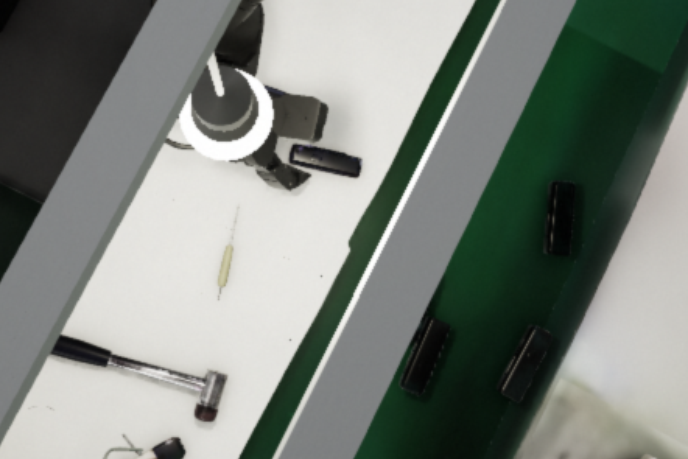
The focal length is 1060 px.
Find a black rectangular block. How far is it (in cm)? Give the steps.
Position in the image: (528, 367)
Edge pixels: (507, 396), (542, 328)
Apparent size = √((542 - 507)² + (396 - 328)²) = 76 px
Actual size ≈ 9.6 cm
Distance = focal length × actual size / apparent size = 1060 × 9.6 / 76 = 133.9 cm
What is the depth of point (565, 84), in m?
1.421
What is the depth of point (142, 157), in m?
0.481
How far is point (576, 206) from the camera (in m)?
1.400
